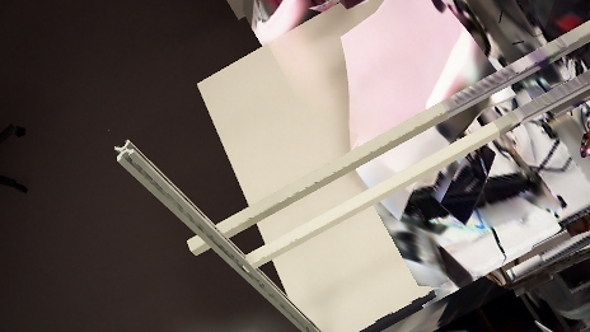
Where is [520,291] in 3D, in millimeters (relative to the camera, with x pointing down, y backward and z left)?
(362, -2117, -649)

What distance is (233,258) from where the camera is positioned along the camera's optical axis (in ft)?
4.840

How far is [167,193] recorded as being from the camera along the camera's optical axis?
124.4 centimetres

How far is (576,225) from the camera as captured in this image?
1.927 metres

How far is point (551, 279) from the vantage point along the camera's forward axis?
2106 mm

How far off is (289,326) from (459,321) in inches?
25.58

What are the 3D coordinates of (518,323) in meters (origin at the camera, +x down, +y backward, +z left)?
(0.549, -2.563, -0.777)

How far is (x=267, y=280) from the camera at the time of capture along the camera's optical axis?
5.316ft

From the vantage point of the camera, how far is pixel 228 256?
1456 millimetres

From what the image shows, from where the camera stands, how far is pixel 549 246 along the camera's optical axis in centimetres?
212.2

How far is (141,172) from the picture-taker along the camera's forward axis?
3.864 ft

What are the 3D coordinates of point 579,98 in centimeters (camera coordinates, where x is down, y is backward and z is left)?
(-14.1, -153.9, -59.3)

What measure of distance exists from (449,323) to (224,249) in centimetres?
144.6

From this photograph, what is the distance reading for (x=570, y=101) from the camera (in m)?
1.534
